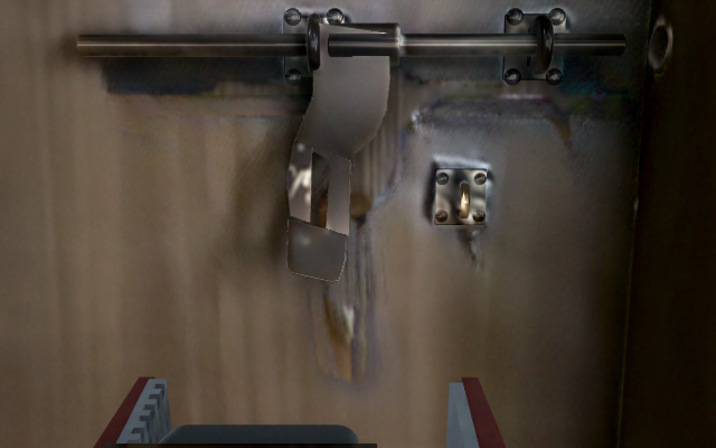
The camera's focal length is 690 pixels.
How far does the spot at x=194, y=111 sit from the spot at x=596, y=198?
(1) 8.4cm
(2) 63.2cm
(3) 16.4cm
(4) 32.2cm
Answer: 3
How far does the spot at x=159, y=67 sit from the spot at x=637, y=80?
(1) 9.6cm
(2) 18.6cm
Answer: 2
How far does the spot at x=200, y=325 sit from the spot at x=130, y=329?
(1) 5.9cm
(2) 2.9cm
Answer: 2
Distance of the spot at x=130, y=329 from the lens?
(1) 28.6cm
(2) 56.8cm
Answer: 1
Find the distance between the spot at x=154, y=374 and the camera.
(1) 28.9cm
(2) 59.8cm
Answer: 1
